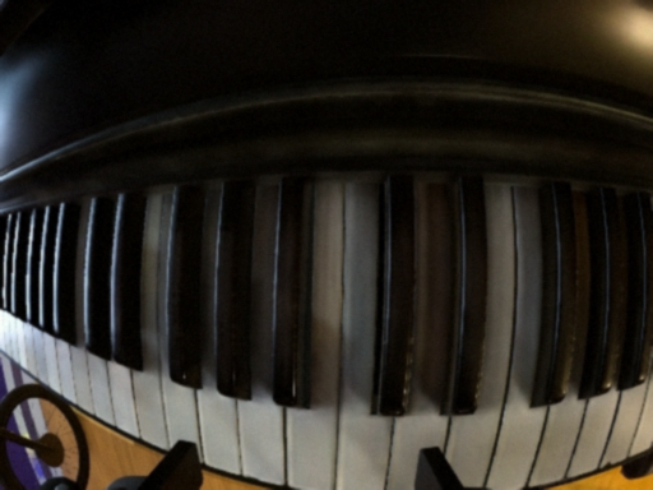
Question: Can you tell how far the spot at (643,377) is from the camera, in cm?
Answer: It's about 7.5cm away.

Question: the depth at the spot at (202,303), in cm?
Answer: Estimated at 13.2cm.

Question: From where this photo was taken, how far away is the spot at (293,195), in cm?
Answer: Close to 11.6cm.

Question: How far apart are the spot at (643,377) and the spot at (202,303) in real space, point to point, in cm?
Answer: Around 21.4cm, point to point.

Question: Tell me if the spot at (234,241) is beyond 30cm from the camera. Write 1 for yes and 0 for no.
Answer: 0

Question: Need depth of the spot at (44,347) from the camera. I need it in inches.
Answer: 6.3in.

